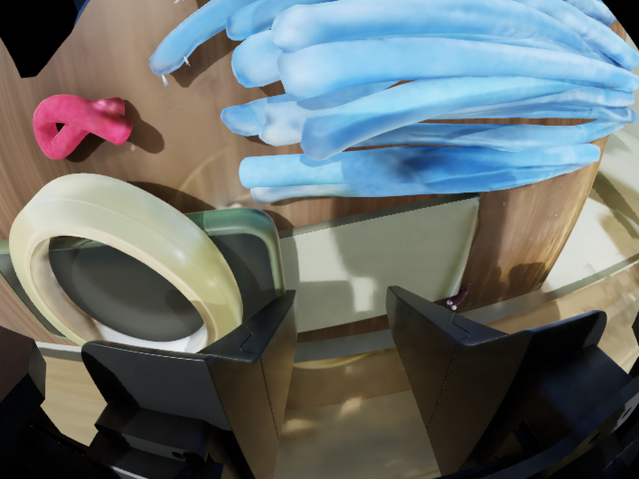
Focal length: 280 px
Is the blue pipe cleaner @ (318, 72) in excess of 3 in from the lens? no
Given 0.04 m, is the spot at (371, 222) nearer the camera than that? no
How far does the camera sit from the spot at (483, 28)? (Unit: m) 0.041 m
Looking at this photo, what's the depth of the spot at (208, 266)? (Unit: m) 0.071 m
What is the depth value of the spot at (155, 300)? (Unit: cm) 9.6 cm
